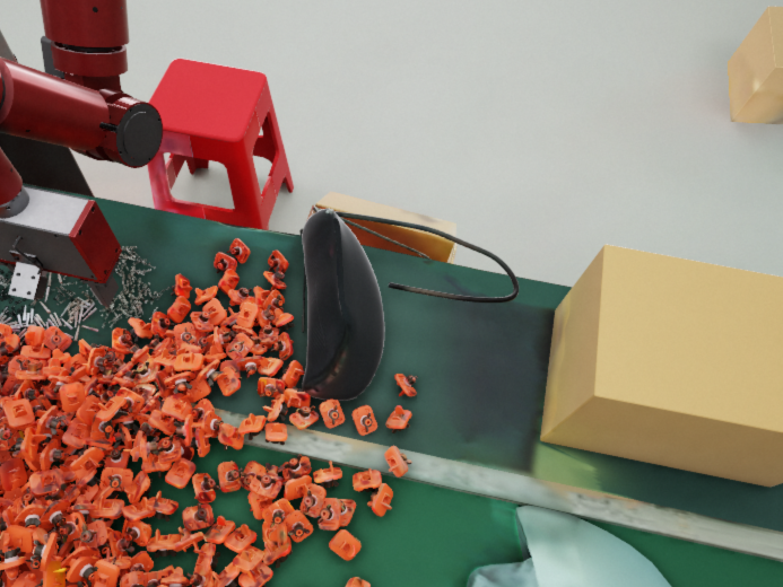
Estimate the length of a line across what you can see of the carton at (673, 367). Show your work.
Real size ≈ 26.1 cm
Edges: (656, 463), (694, 260)
Size in the image = √((694 − 656)² + (463 − 260)²) = 207 px
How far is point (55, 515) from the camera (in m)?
0.63
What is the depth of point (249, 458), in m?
0.73
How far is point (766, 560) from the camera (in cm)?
69.5
